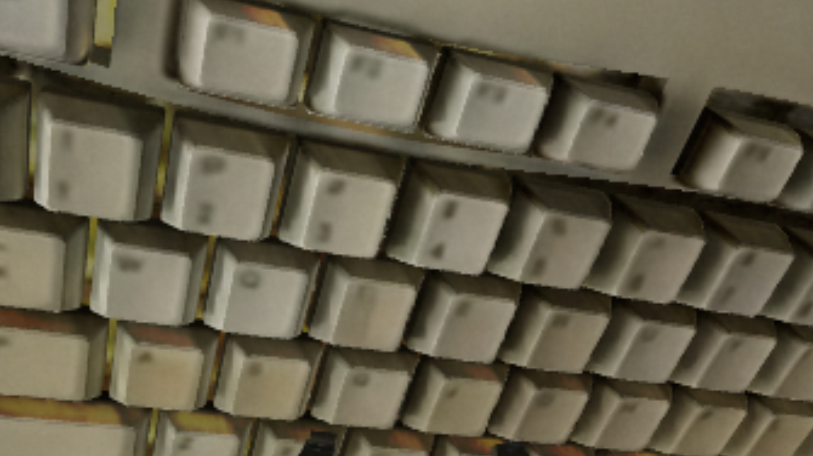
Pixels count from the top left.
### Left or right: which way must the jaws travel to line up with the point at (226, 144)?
left

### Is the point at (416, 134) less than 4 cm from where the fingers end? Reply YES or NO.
NO.

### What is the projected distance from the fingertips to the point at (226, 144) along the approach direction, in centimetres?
3.3

